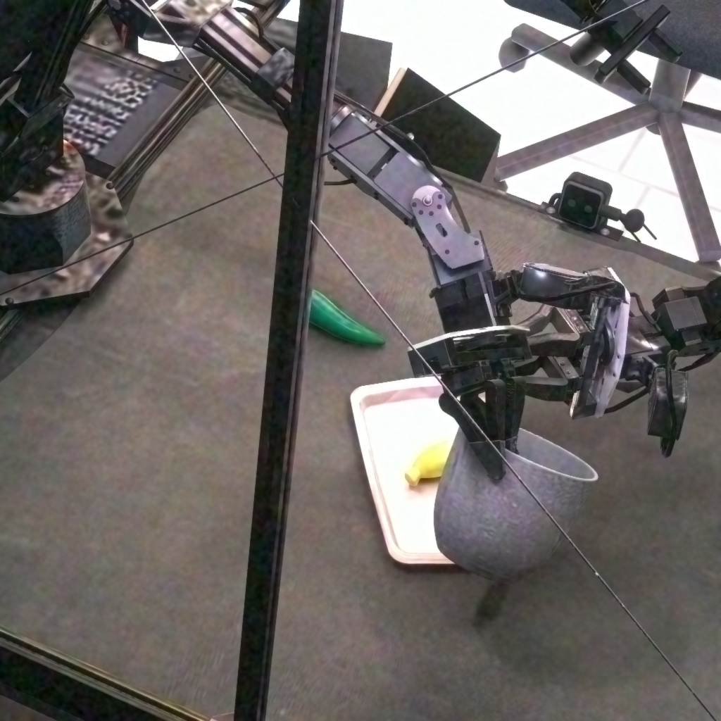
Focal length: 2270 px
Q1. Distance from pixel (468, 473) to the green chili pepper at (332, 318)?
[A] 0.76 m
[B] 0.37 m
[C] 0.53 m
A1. [B] 0.37 m

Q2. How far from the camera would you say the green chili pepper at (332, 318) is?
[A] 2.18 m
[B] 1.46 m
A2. [A] 2.18 m

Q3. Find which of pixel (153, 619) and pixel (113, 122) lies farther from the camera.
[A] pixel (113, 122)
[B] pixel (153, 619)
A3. [A] pixel (113, 122)

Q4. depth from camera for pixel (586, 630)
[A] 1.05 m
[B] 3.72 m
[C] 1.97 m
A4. [C] 1.97 m

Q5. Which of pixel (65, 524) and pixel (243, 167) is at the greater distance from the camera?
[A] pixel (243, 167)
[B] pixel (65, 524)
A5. [A] pixel (243, 167)

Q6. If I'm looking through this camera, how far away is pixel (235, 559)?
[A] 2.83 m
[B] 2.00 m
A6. [B] 2.00 m

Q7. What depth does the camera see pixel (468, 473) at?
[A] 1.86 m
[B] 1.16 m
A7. [A] 1.86 m

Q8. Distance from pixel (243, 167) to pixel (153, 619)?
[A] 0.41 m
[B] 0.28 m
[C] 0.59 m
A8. [C] 0.59 m

